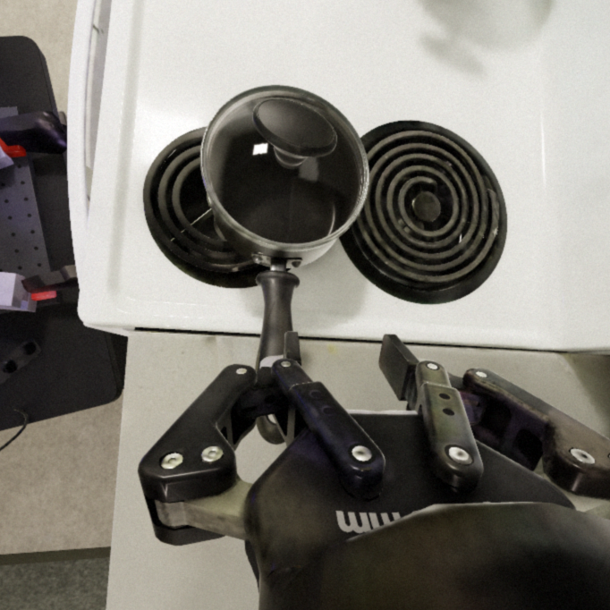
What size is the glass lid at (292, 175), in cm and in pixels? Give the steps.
Physical size ≈ 15.0 cm
Endpoints: (221, 105), (347, 230)
Size in the image = √((347 − 221)² + (230 − 105)²) = 177 px
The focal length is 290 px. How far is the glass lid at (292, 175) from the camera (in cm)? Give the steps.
Distance from the camera = focal length × physical size / size in the image = 290 × 15.0 / 177 = 24.6 cm
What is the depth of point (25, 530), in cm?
105.1
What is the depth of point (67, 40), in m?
1.20
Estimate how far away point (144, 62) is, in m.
0.33
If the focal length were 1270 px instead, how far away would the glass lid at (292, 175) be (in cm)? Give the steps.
Distance from the camera = focal length × physical size / size in the image = 1270 × 15.0 / 177 = 107.6 cm
